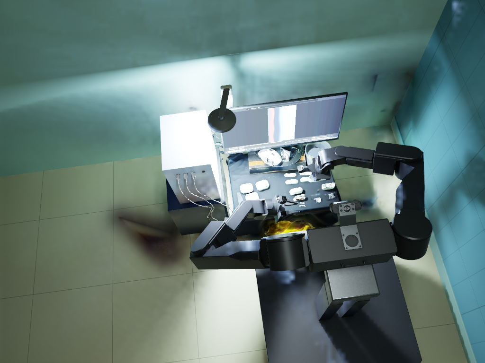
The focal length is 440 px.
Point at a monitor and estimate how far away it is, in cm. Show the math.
Position in the image: (287, 134)
Edge pixels: (222, 141), (340, 125)
Apparent size = sqrt((340 - 222)**2 + (141 - 125)**2) = 119 px
Actual size ~ 52.3 cm
Distance from the camera = focal length * actual size / apparent size = 440 * 52.3 / 119 = 193.4 cm
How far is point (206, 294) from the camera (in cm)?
214.3
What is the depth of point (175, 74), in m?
1.906
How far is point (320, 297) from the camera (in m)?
1.673
